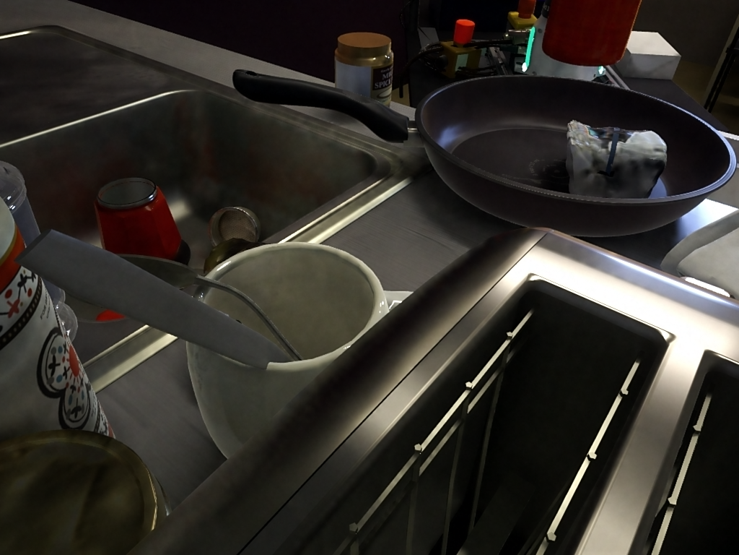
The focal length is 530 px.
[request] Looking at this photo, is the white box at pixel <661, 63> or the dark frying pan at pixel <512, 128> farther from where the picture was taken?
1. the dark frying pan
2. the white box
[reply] 2
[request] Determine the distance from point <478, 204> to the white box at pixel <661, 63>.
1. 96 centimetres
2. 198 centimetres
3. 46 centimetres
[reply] 1
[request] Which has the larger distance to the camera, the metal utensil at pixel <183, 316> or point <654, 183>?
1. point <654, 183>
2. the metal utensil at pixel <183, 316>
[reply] 1
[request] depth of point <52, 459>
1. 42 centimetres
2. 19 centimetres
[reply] 2
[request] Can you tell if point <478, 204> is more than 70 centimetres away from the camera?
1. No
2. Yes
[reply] 1
